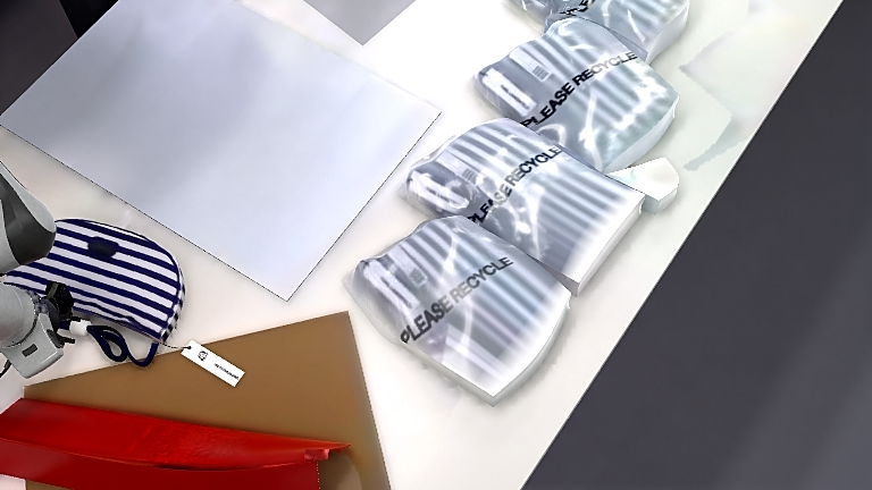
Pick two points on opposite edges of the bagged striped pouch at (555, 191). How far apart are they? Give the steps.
Physical size ≈ 35.1 cm
Edges: (452, 136), (627, 231)
Size in the image = √((627 − 452)² + (231 − 136)²) = 199 px
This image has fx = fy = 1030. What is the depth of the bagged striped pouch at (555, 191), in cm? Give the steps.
Depth = focal length × physical size / size in the image = 1030 × 35.1 / 199 = 181.7 cm
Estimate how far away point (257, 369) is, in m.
1.722
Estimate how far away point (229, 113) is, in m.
1.951
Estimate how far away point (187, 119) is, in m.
1.945
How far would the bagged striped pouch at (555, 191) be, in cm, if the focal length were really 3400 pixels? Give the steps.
Depth = focal length × physical size / size in the image = 3400 × 35.1 / 199 = 599.7 cm
